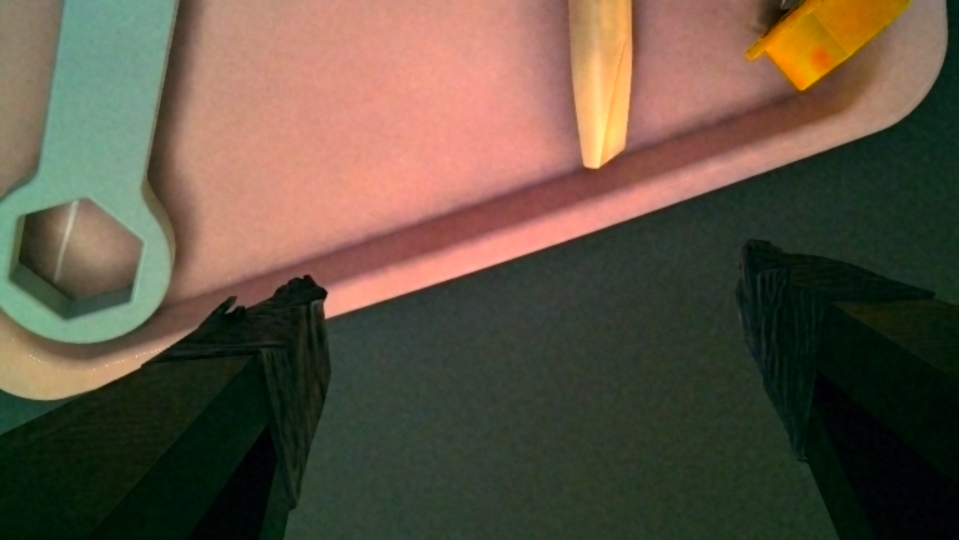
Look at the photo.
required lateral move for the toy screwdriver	right
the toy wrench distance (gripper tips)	0.105 meters
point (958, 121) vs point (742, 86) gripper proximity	point (742, 86)
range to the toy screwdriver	0.211 meters
